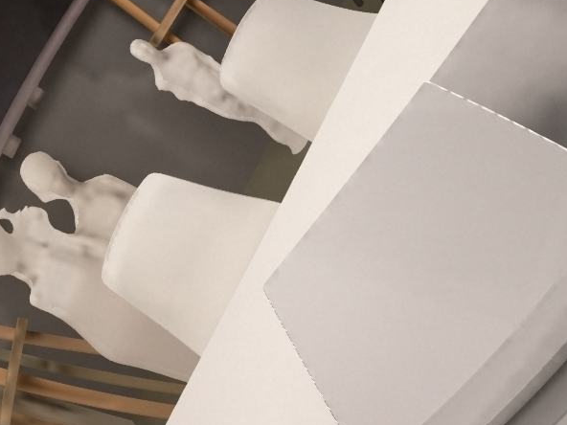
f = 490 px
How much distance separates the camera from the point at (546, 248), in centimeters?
about 24.3 cm
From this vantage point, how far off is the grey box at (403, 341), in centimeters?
about 29.3 cm
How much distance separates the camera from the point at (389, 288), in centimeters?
about 32.0 cm
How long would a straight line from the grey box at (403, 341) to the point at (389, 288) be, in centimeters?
about 4.0 cm
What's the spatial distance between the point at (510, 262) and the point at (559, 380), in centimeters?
about 12.4 cm
